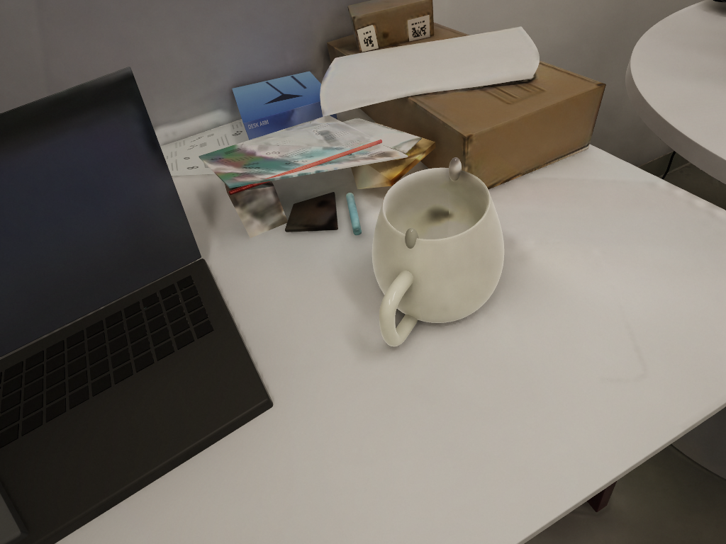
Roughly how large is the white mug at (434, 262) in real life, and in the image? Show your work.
True span: about 13.2 cm
Endpoints: (403, 177), (456, 320)
Span in the image = sqrt((456 - 403)^2 + (320 - 177)^2) = 153 px
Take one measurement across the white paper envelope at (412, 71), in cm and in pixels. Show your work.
True span: about 28.3 cm
Endpoints: (320, 88), (537, 49)
Span in the image = sqrt((537 - 320)^2 + (88 - 49)^2) = 220 px
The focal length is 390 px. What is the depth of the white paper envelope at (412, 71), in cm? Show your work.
Depth = focal length * true span / span in the image = 390 * 28.3 / 220 = 50.2 cm
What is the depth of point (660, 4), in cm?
103.9
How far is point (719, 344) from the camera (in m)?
0.302
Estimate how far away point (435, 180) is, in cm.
35.7
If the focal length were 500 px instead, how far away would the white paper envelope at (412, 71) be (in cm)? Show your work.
Depth = focal length * true span / span in the image = 500 * 28.3 / 220 = 64.3 cm
